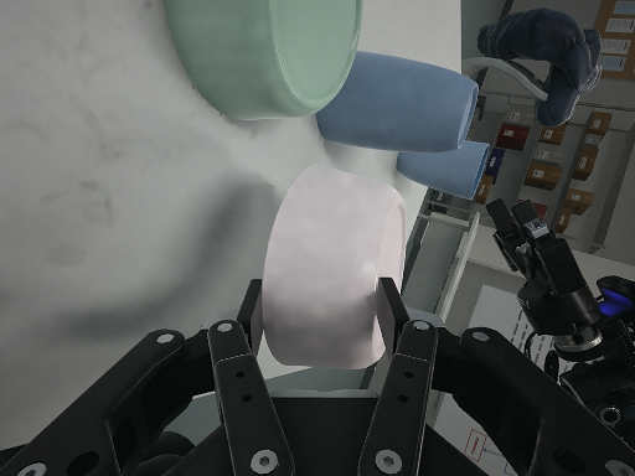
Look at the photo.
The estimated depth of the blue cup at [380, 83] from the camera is 10.2 in.
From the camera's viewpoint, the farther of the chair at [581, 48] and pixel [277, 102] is the chair at [581, 48].
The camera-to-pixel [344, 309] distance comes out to 6.0 in.
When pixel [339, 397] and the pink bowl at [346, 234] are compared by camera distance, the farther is the pink bowl at [346, 234].
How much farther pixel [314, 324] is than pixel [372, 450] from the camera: 3.3 in.
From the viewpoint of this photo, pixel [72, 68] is 5.3 in away.
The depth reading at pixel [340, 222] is 6.2 in.
